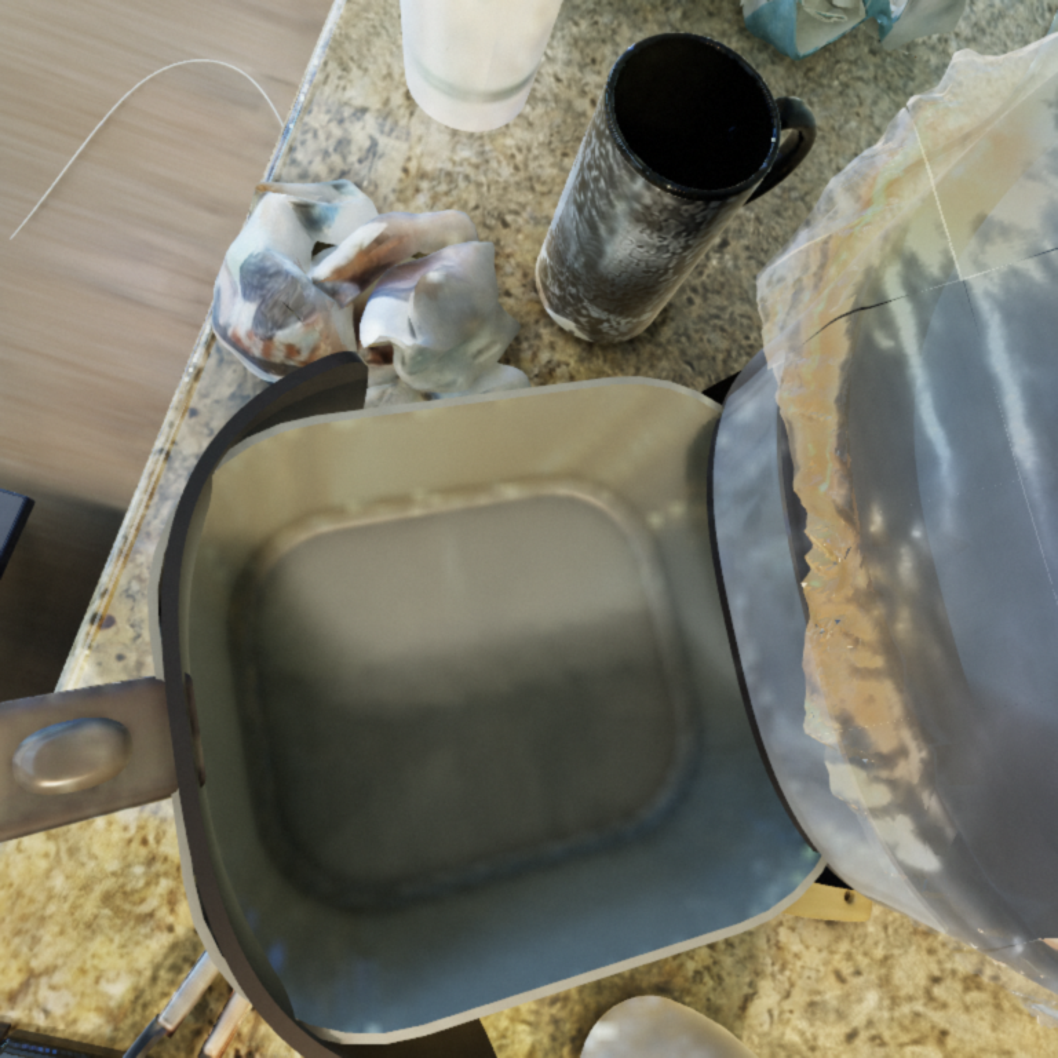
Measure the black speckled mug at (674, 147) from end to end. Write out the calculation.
Actual span ≈ 16.6 cm
Edge pixels: (538, 292), (752, 65)
Span in pixels = √((752 - 538)² + (292 - 65)²) = 312 px
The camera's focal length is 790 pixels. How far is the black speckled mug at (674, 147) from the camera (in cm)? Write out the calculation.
Depth = focal length · actual span / span in pixels = 790 · 16.6 / 312 = 42.0 cm
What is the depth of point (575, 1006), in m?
0.423
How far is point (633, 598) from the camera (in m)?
0.419
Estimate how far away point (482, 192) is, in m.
0.507
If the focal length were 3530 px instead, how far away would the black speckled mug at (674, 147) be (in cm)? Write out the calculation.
Depth = focal length · actual span / span in pixels = 3530 · 16.6 / 312 = 187.8 cm
